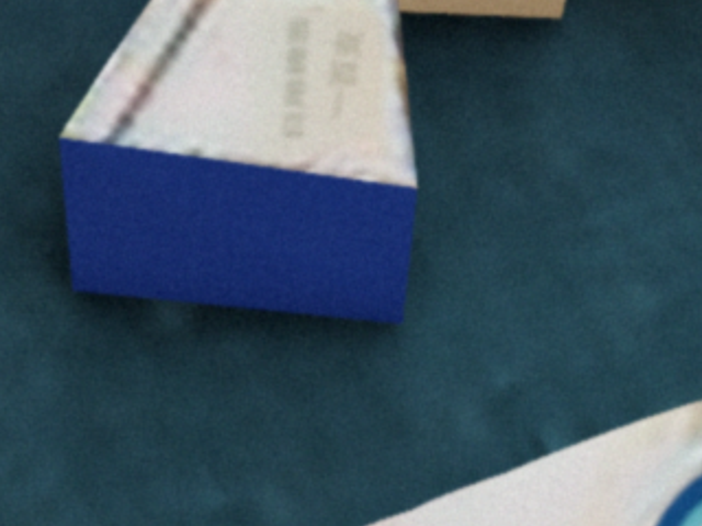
**Question:** i need the depth for the spot at pixel (x=395, y=90)
I need it in cm. A rough figure will do.
**Answer:** 63 cm

**Question:** Estimate how far from the lens the spot at pixel (x=619, y=86) is. I need it in cm. A rough figure will do.
**Answer:** 69 cm

**Question:** Distance of the spot at pixel (x=200, y=518) from the lens in cm? A rough figure will do.
**Answer:** 63 cm

**Question:** i need the depth for the spot at pixel (x=170, y=255)
I need it in cm. A rough figure will do.
**Answer:** 64 cm

**Question:** Is the spot at pixel (x=121, y=279) less than 30 cm away from where the picture was taken?
**Answer:** Nope

**Question:** Distance between the spot at pixel (x=619, y=86) and the spot at pixel (x=170, y=255) please
I need it in cm. A rough figure will do.
**Answer:** 12 cm

